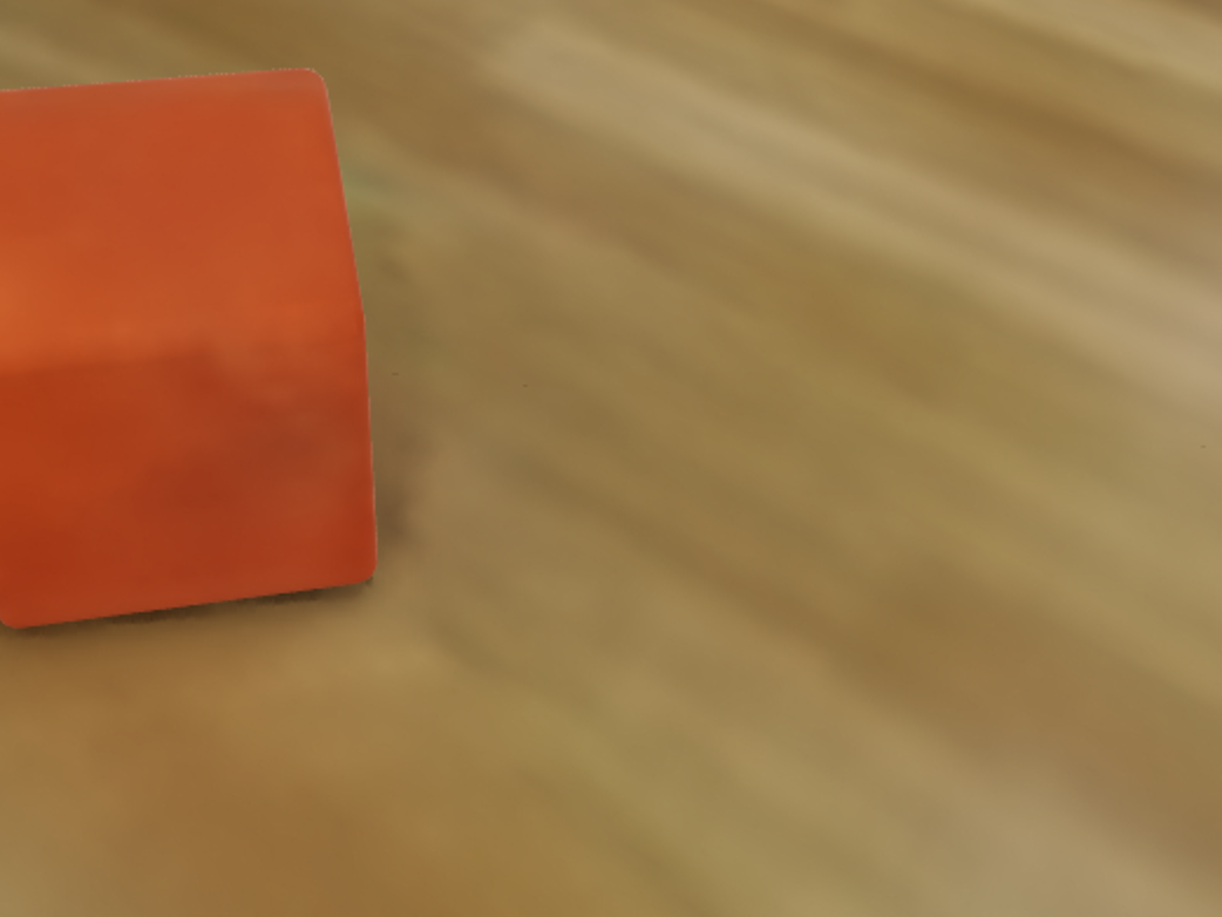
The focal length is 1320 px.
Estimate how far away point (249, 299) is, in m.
0.143
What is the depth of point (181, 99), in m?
0.167
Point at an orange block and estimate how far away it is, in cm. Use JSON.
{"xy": [59, 369], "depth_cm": 13.9}
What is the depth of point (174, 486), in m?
0.157
